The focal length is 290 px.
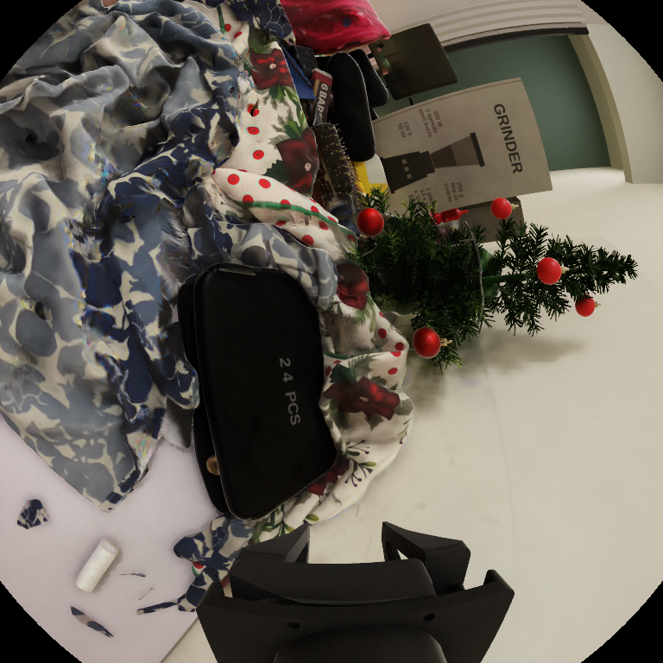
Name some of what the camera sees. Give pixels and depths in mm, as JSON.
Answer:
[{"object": "black round hair brush", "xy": [331, 149], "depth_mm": 300}, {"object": "small green tree", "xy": [395, 284], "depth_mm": 396}]

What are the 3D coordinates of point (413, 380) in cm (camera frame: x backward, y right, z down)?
(-41.4, 12.3, 7.3)

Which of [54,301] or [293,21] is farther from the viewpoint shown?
[293,21]

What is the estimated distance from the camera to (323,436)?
306 mm

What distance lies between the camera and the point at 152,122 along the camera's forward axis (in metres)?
0.164

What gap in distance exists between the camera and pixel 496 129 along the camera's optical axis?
332 millimetres

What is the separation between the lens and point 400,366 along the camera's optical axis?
303 mm

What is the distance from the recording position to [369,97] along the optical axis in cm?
40.1

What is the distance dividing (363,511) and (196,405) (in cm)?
19.9

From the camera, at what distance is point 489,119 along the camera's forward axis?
1.076 feet

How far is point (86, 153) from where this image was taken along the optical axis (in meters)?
0.117

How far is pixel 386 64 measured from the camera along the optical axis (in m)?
0.556

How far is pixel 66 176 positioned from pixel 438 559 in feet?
0.965

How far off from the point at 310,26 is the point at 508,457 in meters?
0.627

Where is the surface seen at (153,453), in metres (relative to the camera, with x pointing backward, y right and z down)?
(-0.190, -0.148, 0.101)

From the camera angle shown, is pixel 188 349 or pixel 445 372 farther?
pixel 445 372

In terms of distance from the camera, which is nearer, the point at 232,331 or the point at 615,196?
the point at 232,331

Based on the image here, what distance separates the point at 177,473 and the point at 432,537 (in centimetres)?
21.2
